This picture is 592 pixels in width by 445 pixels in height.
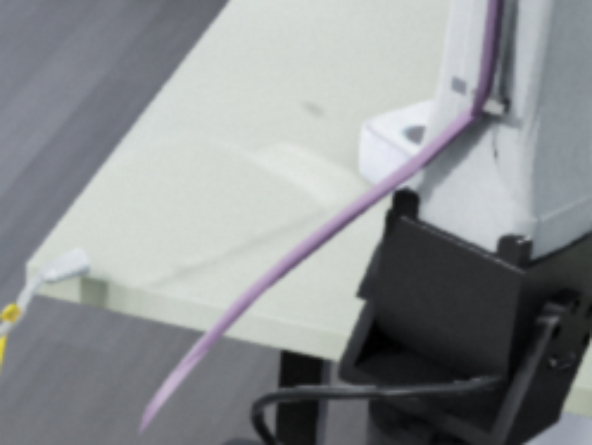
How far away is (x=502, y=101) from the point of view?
1.17 meters

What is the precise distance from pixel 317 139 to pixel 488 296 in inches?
16.05

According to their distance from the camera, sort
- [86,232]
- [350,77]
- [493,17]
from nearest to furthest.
[493,17]
[86,232]
[350,77]

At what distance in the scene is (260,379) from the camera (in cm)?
277.8

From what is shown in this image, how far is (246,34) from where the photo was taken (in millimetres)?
1694

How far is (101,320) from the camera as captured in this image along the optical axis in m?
2.85

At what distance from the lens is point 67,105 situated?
321.2cm

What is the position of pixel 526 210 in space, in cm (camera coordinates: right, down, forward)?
(8.8, -0.4, 118.4)

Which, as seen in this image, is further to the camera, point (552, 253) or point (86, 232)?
point (86, 232)

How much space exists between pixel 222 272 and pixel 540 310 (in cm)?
29.3

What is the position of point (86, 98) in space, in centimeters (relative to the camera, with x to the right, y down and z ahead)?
(-21.7, -12.8, 322.9)

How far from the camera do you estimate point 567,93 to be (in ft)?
3.88

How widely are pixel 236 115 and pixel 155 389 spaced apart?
1163 millimetres

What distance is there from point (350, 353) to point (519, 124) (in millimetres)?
131

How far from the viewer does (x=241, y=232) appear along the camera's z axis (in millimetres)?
1505

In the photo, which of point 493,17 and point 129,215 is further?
point 129,215

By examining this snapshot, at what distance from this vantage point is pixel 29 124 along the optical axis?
10.398ft
